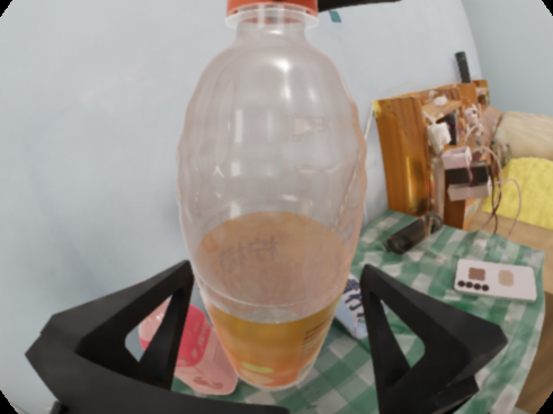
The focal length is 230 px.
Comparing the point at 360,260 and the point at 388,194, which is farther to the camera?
the point at 388,194

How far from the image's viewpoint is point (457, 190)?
385 millimetres

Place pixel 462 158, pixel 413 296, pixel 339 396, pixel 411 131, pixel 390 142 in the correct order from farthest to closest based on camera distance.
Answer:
pixel 390 142 > pixel 411 131 > pixel 462 158 > pixel 339 396 > pixel 413 296

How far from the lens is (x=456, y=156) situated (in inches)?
13.59

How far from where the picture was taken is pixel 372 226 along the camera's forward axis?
52.2 cm

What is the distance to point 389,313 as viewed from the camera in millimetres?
301

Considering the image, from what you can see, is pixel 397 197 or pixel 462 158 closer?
pixel 462 158

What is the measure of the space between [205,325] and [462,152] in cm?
51.8

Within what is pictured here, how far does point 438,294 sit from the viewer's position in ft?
0.932

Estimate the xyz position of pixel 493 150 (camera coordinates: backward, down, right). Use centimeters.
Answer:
(-56.2, -20.6, 80.4)

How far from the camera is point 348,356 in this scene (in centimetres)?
26.6

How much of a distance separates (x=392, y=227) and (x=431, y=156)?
188 millimetres

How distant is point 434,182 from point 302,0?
512 millimetres

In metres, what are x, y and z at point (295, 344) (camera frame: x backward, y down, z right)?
(-0.103, 0.071, 0.010)

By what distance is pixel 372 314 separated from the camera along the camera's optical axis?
9.4 cm

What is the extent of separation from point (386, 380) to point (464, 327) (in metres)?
0.049

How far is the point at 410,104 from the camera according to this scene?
377 mm
